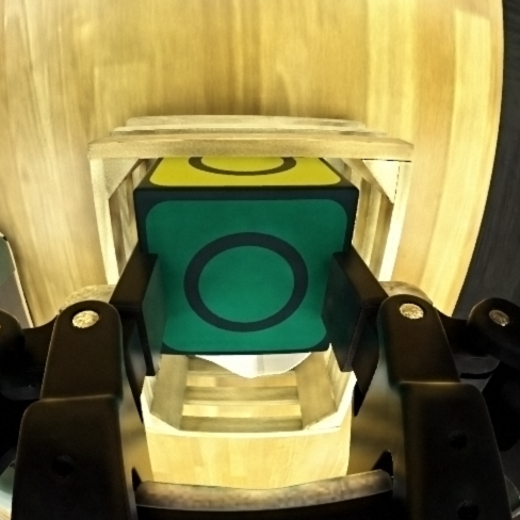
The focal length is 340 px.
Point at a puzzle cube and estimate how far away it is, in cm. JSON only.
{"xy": [244, 270], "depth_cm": 8.3}
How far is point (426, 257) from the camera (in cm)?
18.3
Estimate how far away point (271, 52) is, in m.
0.144
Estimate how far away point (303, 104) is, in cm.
15.3
